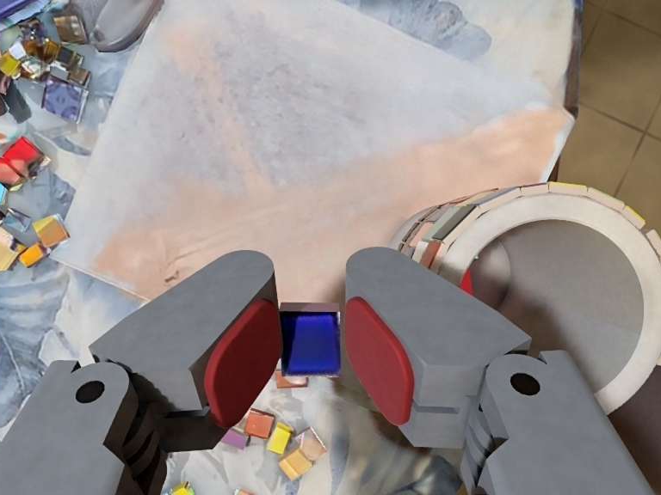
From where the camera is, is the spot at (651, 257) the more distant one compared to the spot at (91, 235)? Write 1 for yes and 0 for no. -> 0
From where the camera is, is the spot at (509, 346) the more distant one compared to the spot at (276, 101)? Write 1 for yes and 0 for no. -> 0
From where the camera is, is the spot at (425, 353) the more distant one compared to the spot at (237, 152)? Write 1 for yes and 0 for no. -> 0
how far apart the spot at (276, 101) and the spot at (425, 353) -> about 25.5 centimetres
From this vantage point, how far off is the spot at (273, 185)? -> about 32.8 centimetres
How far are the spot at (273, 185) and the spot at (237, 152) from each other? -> about 3.3 centimetres
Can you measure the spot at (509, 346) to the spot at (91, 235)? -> about 30.1 centimetres
